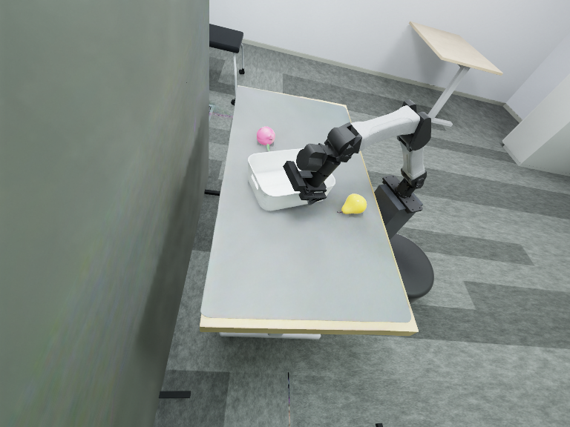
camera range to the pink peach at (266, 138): 1.09 m
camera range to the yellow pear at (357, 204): 0.94 m
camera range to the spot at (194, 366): 1.25 m
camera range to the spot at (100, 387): 0.54 m
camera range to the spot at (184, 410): 1.15 m
